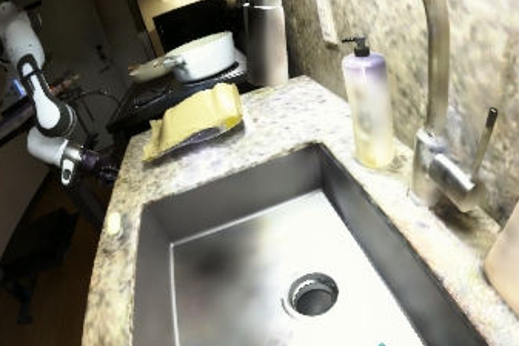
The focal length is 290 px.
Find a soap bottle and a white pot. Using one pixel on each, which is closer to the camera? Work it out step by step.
Soap bottle: at (368, 125), depth ≈ 41.3 cm
White pot: at (196, 62), depth ≈ 84.1 cm
Comparison: 41.3 < 84.1
Closer: soap bottle
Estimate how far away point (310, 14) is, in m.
0.67
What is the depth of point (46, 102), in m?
0.55
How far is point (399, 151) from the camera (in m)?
0.48
